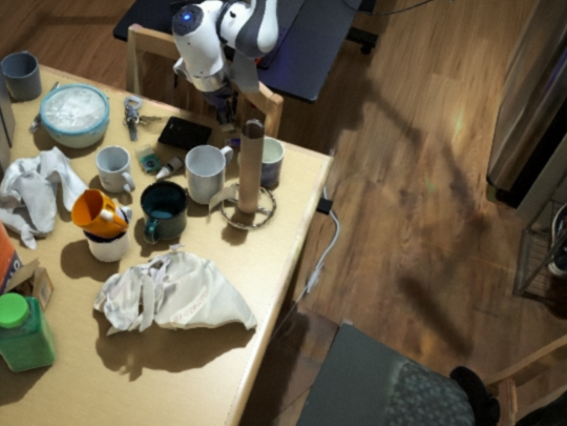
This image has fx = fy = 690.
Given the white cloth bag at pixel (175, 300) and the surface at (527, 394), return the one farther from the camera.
the surface at (527, 394)

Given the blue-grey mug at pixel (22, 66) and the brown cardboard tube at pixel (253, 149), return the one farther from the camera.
the blue-grey mug

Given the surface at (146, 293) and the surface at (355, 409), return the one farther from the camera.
the surface at (355, 409)

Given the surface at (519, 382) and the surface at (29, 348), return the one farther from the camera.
the surface at (519, 382)

